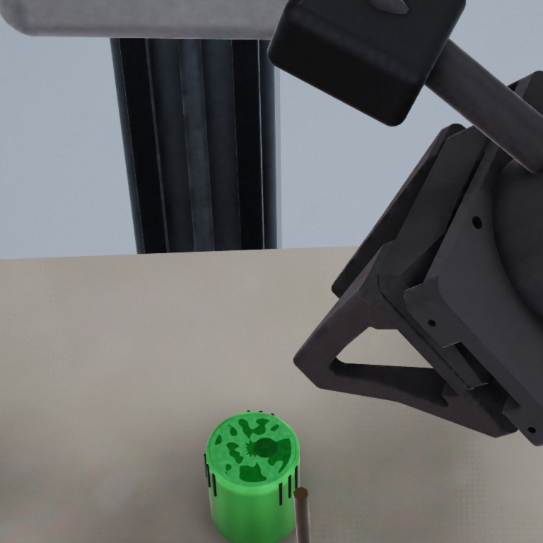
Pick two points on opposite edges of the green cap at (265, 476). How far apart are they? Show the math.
Actual size ≈ 3.6 cm
Edge pixels: (206, 476), (299, 476)
Size in pixels = 299 - 206 = 93 px
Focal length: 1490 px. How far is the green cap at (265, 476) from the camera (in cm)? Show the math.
Depth = focal length × actual size / size in pixels = 1490 × 3.6 / 93 = 57.7 cm
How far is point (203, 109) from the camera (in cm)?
94.3
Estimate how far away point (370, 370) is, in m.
0.479
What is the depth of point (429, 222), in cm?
43.1
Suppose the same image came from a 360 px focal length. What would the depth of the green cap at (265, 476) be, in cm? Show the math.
Depth = focal length × actual size / size in pixels = 360 × 3.6 / 93 = 13.9 cm
